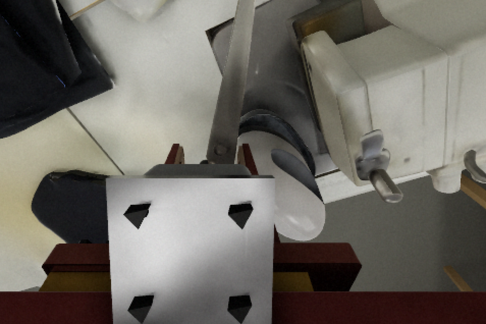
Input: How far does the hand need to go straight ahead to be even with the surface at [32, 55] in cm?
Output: 8.8 centimetres
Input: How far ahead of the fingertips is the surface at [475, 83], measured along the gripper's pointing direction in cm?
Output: 2.3 centimetres
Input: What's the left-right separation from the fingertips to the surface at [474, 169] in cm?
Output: 17.1 centimetres right
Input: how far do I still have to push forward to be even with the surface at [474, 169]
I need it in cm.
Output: 1.1 centimetres
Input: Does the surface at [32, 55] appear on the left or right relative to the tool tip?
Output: left
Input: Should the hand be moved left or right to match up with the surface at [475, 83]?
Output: right
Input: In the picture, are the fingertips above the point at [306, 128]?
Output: no
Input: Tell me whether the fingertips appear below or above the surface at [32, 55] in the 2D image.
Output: below
